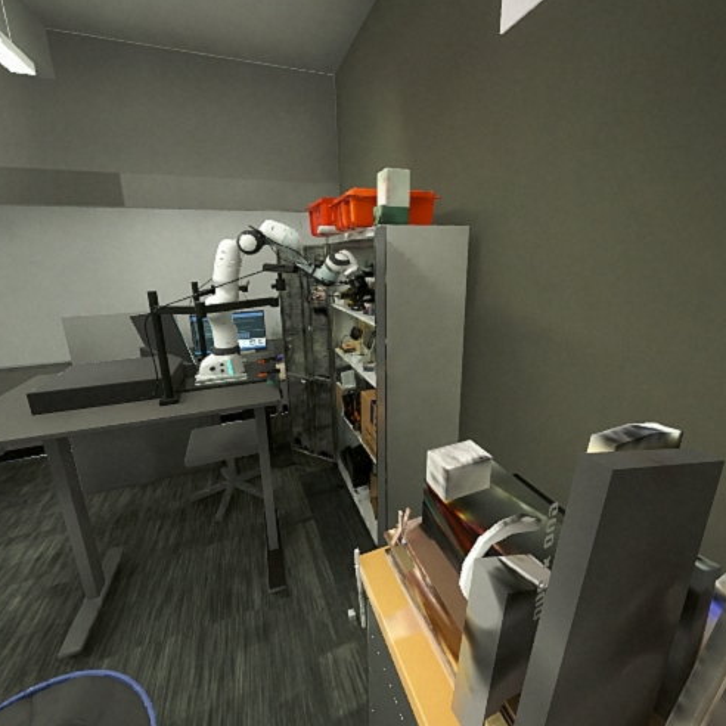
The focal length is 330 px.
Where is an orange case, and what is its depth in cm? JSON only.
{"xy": [346, 208], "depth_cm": 153.6}
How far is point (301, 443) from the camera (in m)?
2.636
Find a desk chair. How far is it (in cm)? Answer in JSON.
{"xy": [214, 446], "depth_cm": 216.9}
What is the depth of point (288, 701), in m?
1.299
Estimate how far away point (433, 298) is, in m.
1.494
